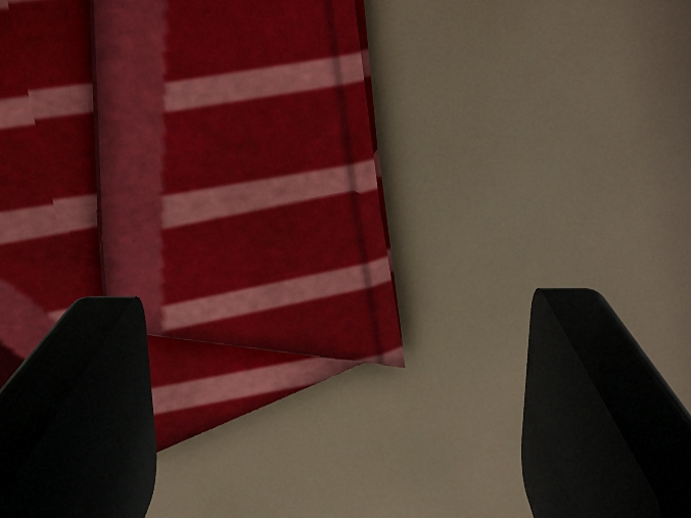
Looking at this photo, what's the depth of the spot at pixel <420, 222> in metres? A rough figure will do.
The spot at pixel <420, 222> sits about 0.22 metres away.
How far is the spot at pixel <555, 89> from where the picture was taken in metres? A rough figure will do.
0.22 metres from the camera.
Okay, the spot at pixel <35, 77> versus the spot at pixel <657, 406>: which one's closer to the camera?
The spot at pixel <657, 406> is in front.
The spot at pixel <222, 28> is how far from the camera in metres? A rough figure will do.
I'd say 0.19 metres.
